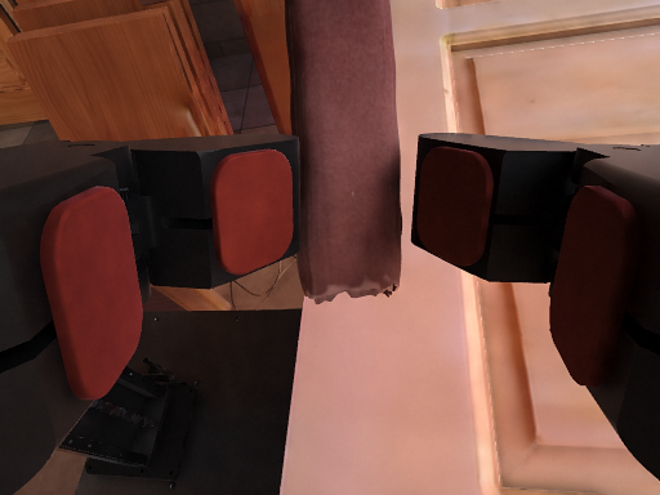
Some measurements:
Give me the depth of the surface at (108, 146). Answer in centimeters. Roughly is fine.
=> 10 cm, roughly.
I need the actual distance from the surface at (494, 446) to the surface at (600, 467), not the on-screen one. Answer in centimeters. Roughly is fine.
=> Just about 6 cm.
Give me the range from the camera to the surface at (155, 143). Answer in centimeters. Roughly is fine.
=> 12 cm or so.
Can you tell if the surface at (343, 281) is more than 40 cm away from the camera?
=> No
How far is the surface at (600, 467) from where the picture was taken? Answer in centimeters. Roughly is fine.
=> I'd say 27 cm.
